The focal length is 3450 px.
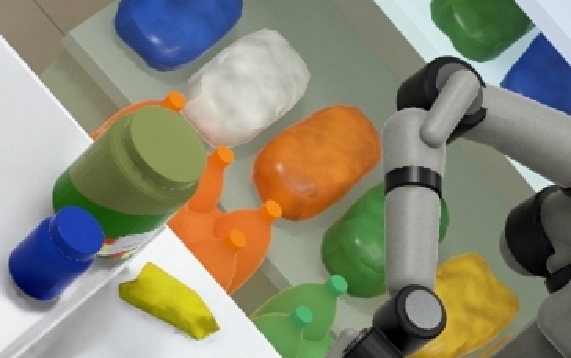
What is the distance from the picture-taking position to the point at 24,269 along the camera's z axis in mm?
3669

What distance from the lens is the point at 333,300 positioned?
205.55 inches

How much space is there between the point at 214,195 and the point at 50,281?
5.218 feet

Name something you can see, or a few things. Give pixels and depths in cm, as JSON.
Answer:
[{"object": "blue container", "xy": [52, 239], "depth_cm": 364.2}]

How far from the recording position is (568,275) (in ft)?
13.131

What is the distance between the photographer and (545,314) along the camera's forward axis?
4.022 m

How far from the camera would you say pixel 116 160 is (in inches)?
145.82

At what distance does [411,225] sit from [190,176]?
0.806ft

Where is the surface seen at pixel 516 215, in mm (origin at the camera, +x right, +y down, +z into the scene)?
(272, 43, 4056)

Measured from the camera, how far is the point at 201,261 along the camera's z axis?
5140mm

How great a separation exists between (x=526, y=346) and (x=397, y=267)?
1.355ft

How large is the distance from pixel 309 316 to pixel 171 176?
4.760 ft

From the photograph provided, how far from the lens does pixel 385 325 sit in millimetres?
3701

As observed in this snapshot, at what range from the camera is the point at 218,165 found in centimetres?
521.8

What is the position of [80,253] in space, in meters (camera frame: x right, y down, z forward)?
(-0.216, 0.079, 3.638)
